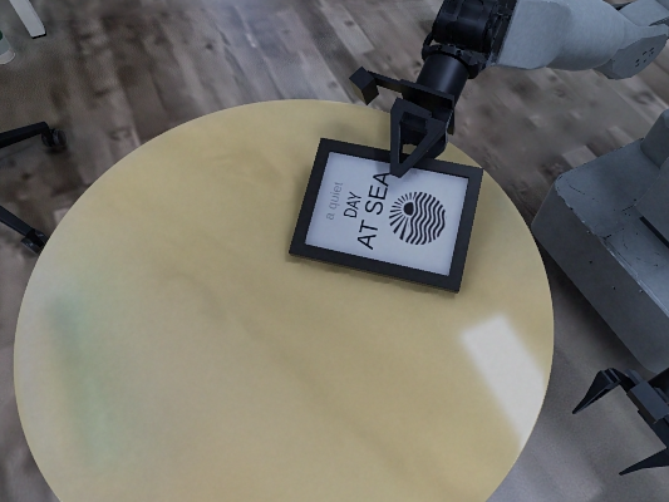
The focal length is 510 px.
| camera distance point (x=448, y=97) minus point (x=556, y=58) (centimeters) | -15.3 |
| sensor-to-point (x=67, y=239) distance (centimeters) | 64.6 |
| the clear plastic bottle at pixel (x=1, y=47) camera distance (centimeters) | 186.7 |
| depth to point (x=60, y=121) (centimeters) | 175.7 |
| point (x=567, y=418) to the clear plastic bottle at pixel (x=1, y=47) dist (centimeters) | 219.4 |
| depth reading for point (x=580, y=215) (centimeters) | 119.4 |
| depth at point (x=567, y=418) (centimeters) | 120.2 |
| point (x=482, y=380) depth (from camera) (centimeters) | 53.8 |
